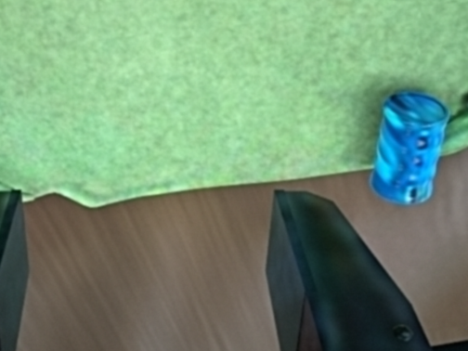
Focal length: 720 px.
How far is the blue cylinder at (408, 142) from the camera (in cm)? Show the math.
Physical size ≈ 4.1 cm
Edge pixels: (394, 202), (420, 93)
Size in pixels = √((420 − 394)² + (202 − 93)²) = 112 px
Distance from the camera = focal length × physical size / size in pixels = 720 × 4.1 / 112 = 26.4 cm
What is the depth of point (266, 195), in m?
0.300
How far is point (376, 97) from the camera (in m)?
0.267
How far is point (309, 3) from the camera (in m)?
0.249
